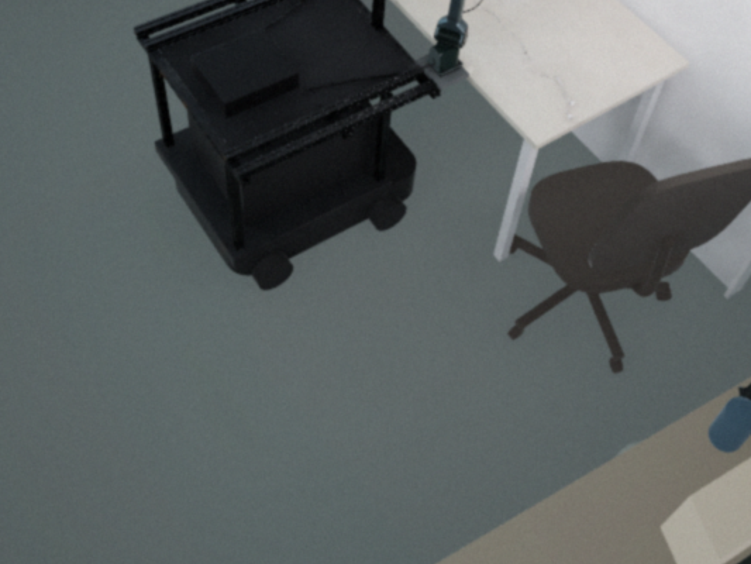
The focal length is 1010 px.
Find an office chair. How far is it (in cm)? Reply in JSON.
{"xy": [599, 217], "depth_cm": 335.3}
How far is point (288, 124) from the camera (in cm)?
310.8
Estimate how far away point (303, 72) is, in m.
3.279
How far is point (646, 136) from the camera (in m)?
3.820
